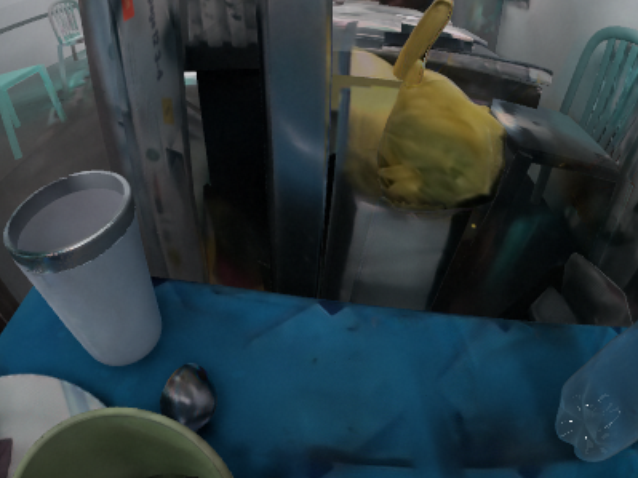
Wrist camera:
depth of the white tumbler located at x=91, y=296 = 0.181 m
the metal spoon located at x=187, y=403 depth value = 0.228 m
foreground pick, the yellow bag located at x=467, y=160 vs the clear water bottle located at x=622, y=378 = the clear water bottle
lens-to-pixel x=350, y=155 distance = 0.471 m
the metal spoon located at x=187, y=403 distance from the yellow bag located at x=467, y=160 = 0.334 m
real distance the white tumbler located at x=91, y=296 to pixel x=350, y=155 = 0.368 m
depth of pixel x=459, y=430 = 0.230 m
